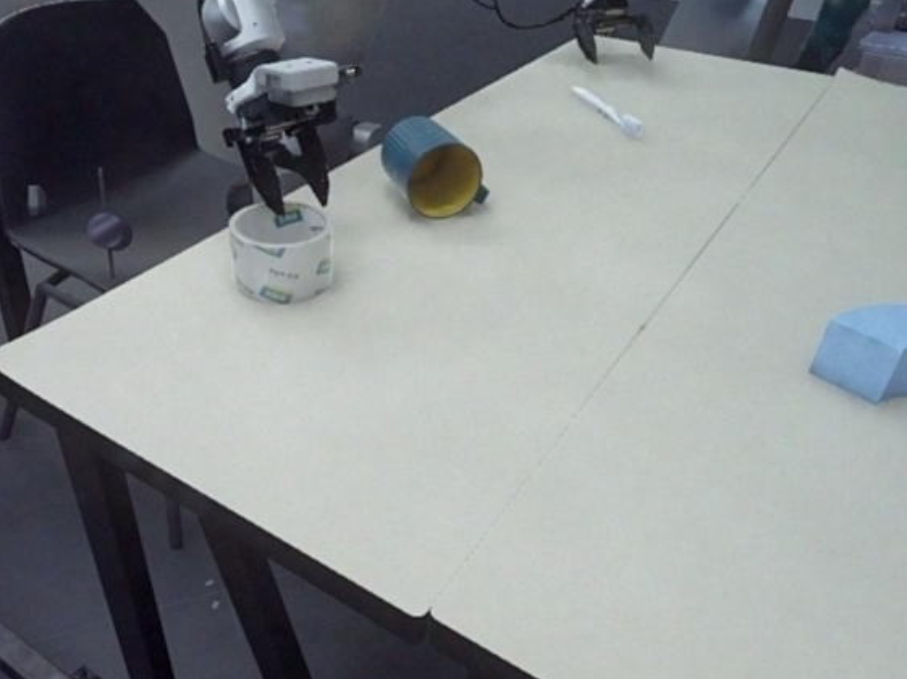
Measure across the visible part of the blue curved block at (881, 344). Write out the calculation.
Real span ≈ 7.5 cm
Edges: (881, 303), (881, 402)
Apparent span = 402 − 303 = 99 px
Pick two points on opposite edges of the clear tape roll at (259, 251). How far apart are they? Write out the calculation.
Real span ≈ 8.5 cm
Edges: (231, 253), (331, 253)
Apparent span = 331 − 231 = 100 px
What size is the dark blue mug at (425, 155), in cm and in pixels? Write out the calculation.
Real span ≈ 11.6 cm
Edges: (399, 122), (465, 208)
Apparent span = √((465 − 399)² + (208 − 122)²) = 108 px
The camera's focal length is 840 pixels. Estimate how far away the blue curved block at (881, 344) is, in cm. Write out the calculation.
Depth = focal length × real span / apparent span = 840 × 7.5 / 99 = 63.6 cm
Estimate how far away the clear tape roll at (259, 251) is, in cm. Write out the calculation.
Depth = focal length × real span / apparent span = 840 × 8.5 / 100 = 71.4 cm
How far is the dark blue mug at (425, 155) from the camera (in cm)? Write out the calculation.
Depth = focal length × real span / apparent span = 840 × 11.6 / 108 = 90.2 cm
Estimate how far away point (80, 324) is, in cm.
68.7
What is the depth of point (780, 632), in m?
0.448
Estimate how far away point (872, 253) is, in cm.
80.2
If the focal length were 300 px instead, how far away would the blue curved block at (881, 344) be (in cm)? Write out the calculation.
Depth = focal length × real span / apparent span = 300 × 7.5 / 99 = 22.7 cm
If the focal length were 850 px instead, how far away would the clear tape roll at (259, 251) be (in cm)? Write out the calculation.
Depth = focal length × real span / apparent span = 850 × 8.5 / 100 = 72.2 cm
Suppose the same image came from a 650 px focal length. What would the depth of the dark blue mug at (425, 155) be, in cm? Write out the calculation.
Depth = focal length × real span / apparent span = 650 × 11.6 / 108 = 69.8 cm
